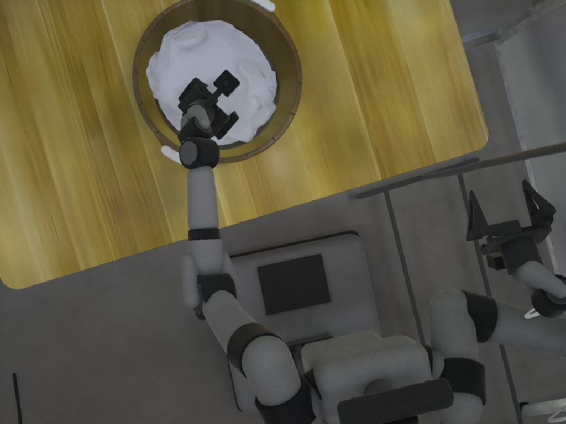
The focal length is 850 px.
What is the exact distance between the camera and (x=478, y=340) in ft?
5.111

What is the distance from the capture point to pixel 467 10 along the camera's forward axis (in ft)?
9.258

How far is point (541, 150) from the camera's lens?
1699 mm

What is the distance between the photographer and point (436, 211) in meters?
2.811

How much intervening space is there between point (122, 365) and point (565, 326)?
1.567 meters

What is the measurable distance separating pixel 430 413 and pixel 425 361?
144.1 centimetres

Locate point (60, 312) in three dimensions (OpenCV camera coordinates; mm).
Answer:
(-703, 319, 2697)

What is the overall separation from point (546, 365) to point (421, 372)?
5.130 feet

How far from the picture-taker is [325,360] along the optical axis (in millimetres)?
1460

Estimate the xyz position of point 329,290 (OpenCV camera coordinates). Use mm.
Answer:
(140, 237, 2587)

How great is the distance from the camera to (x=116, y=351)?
2713 mm

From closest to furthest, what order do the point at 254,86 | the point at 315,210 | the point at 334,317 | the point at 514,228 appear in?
1. the point at 514,228
2. the point at 254,86
3. the point at 334,317
4. the point at 315,210

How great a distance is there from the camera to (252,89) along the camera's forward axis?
6.311 ft

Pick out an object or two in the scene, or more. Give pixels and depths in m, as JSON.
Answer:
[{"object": "black clothes rack", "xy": [543, 150], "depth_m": 1.693}]

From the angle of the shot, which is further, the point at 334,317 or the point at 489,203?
the point at 489,203

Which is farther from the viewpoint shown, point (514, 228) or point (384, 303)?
point (384, 303)

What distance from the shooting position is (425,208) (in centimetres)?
280.7

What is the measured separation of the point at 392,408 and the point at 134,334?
156.7cm
